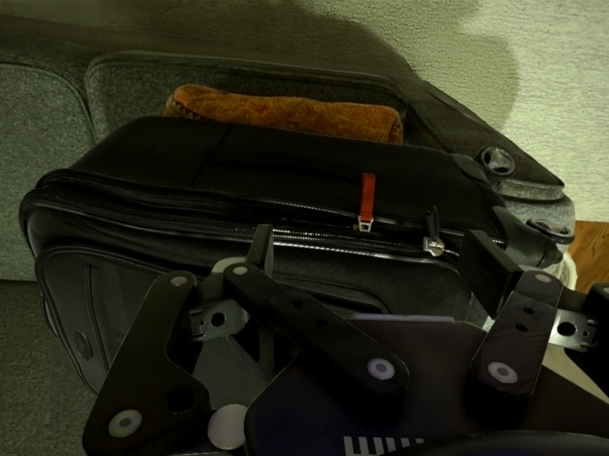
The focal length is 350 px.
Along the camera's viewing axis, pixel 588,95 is forty-one inches out.
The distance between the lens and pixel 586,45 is thirty-eight inches.
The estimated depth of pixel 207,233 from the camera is twelve inches.
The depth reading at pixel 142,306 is four inches.
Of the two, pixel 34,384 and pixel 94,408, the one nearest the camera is pixel 94,408.
